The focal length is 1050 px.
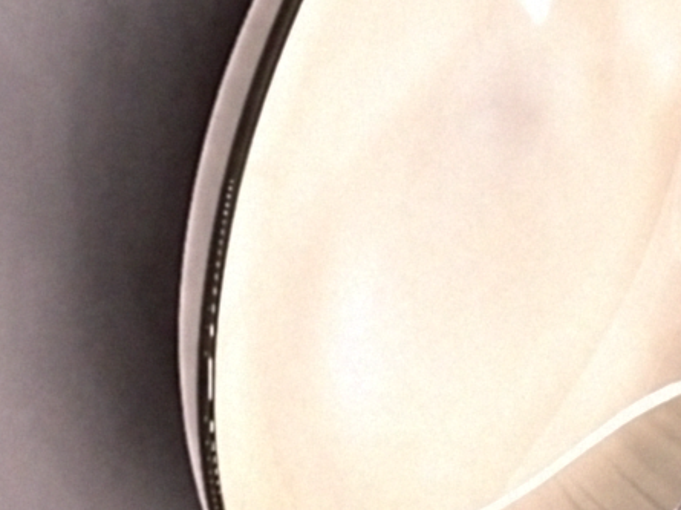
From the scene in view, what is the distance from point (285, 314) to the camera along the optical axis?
16.0 cm

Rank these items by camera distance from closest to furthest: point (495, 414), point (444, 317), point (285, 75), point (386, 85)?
1. point (285, 75)
2. point (386, 85)
3. point (444, 317)
4. point (495, 414)

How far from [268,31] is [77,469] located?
73mm

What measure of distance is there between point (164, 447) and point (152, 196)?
0.041 meters

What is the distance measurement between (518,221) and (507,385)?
0.038 m

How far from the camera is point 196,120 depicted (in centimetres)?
14.5

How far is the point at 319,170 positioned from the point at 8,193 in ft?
0.156

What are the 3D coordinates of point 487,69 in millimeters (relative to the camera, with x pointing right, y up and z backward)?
(25, 31, -179)

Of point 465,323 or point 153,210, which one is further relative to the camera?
point 465,323

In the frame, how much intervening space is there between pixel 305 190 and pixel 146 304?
0.029m

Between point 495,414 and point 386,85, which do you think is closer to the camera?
point 386,85

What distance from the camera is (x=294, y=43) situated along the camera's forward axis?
13.8cm

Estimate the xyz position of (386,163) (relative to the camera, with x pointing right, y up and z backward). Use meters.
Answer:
(0.007, 0.015, -0.168)

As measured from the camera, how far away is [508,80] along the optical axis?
0.605 feet

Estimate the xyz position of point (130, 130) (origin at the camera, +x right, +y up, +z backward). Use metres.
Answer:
(-0.028, 0.016, -0.138)

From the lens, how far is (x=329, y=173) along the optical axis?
0.159 m

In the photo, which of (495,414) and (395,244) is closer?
(395,244)

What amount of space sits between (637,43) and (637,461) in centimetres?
9.3

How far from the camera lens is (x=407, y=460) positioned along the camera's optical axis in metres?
0.198

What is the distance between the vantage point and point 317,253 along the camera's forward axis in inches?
6.39

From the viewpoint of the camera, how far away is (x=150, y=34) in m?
0.136

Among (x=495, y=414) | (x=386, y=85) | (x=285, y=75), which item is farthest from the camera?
(x=495, y=414)

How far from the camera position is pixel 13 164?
0.417 ft
